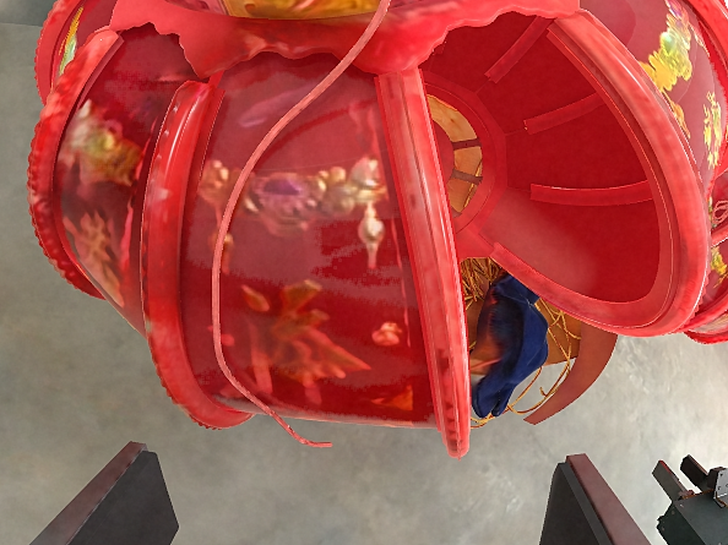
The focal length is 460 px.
what's the forward distance to the point at (x=218, y=401) from the fingertips along the gripper's axis
Answer in a sentence.
Answer:
Only counting the approach direction, the point at (x=218, y=401) is forward of the fingertip plane by 15.5 centimetres.
Relative to the TCP, is the point at (x=608, y=254) off to the right?
Answer:
Yes.
gripper to the point at (x=218, y=401): go left or go right? Answer in a sentence.
Answer:
In the photo, the point at (x=218, y=401) is found to the left of the gripper.
How far forward along the tool axis does the point at (x=608, y=254) sit relative to the gripper's fingertips? Answer in a sentence.
Answer:
The axial distance from the jaws to the point at (x=608, y=254) is 31.6 centimetres.
